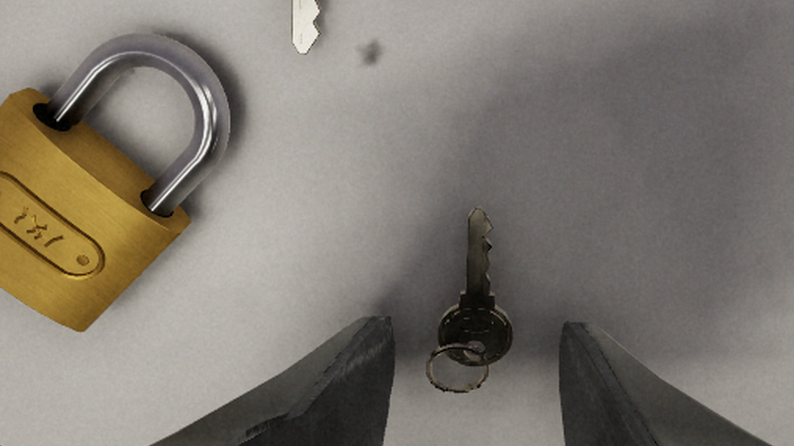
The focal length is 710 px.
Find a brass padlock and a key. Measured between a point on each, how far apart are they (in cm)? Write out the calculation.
Brass padlock: pixel (47, 243), depth ≈ 12.9 cm
Key: pixel (497, 338), depth ≈ 14.8 cm
Offset in the image plane ≈ 8.5 cm
Depth offset = 14.8 − 12.9 = 1.9 cm
Distance = √(offset in the image plane² + depth offset²) = √(8.5² + 1.9²) = 8.7 cm
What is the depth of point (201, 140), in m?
0.126
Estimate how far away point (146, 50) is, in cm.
12.3
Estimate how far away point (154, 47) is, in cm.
12.3
